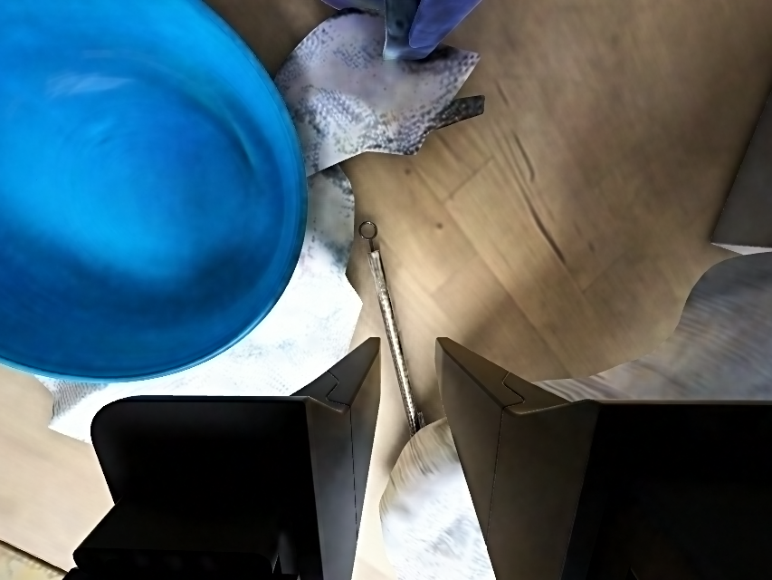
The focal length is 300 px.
> How far away is pixel [563, 245] from the hand's fingertips?
[A] 9.4in
[B] 4.4in
[C] 19.8in
B
> How far away is pixel [476, 118] from the hand's fingertips?
[A] 33.9in
[B] 17.1in
[C] 4.4in
[D] 8.6in
C
> How far away is pixel [569, 118] from the hand's fingertips?
[A] 5.5in
[B] 2.6in
[C] 11.8in
A
